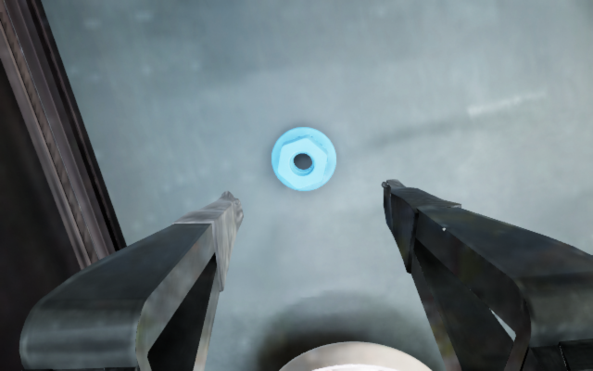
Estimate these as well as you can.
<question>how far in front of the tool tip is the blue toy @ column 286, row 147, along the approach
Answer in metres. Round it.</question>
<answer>Around 0.07 metres to go.</answer>
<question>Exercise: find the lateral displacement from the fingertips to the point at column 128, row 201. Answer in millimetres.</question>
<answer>Looks like 100 millimetres to the left.</answer>
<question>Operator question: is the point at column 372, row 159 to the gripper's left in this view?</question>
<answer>No</answer>
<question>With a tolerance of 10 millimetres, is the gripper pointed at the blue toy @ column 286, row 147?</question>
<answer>No</answer>
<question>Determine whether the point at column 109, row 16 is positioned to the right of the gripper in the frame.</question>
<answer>No</answer>
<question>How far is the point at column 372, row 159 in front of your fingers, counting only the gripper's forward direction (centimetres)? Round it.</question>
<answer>About 8 centimetres.</answer>
